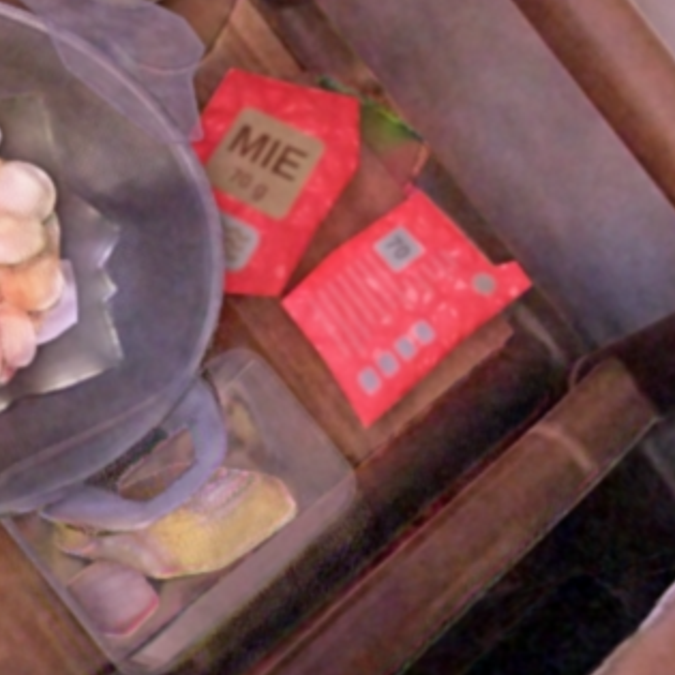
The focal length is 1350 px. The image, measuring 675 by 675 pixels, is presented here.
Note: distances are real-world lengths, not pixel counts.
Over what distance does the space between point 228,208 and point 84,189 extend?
0.288 ft

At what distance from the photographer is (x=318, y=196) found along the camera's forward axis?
2.891 feet

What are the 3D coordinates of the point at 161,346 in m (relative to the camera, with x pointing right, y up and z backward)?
(-0.102, -0.004, -0.826)

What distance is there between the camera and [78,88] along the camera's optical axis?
2.792ft

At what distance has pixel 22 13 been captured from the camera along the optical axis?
82.8cm

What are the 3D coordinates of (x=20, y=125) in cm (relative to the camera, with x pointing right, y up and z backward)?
(-19.3, 13.2, -85.9)

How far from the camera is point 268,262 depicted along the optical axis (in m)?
0.863

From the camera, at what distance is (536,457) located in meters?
0.838

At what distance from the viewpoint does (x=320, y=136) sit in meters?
0.896

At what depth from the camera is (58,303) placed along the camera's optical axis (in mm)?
853

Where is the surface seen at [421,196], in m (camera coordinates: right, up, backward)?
(0.058, 0.099, -0.941)

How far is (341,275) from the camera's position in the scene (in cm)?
89.6

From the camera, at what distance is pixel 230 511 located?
0.832 metres
